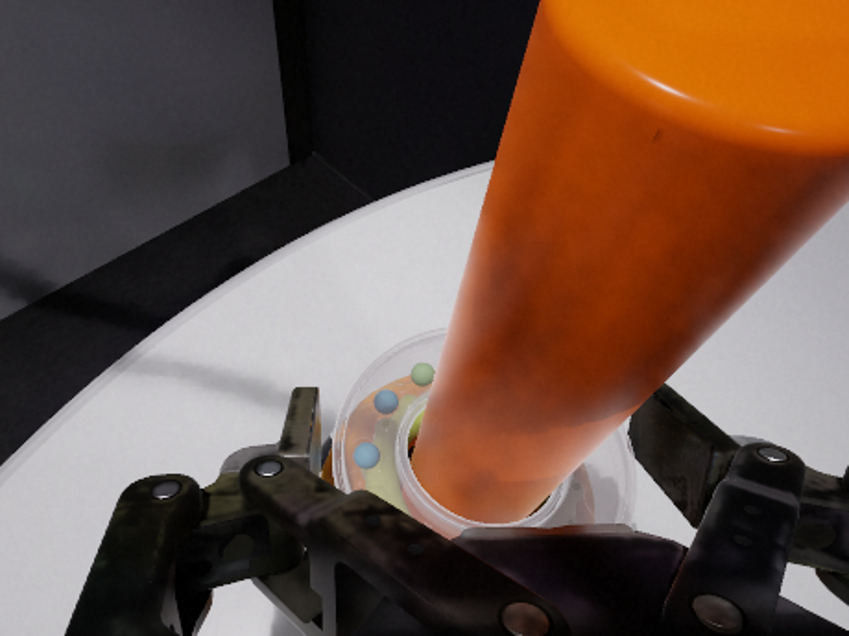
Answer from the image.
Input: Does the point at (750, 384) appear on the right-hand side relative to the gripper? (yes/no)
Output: yes
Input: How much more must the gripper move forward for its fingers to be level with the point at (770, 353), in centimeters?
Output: Looks like 8.8 centimeters.
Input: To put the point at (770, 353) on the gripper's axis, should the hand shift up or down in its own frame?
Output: Move down.
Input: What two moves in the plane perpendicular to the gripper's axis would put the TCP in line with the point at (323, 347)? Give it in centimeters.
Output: Shift 4.8 centimeters left and 2.0 centimeters down.
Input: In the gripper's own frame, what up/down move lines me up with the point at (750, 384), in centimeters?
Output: Move 3.4 centimeters down.
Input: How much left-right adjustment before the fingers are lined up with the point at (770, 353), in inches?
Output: Roughly 6.3 inches right.
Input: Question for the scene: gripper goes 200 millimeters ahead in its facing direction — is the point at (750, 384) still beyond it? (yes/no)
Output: no
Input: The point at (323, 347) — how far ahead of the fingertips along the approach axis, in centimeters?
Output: I'd say 9.2 centimeters.
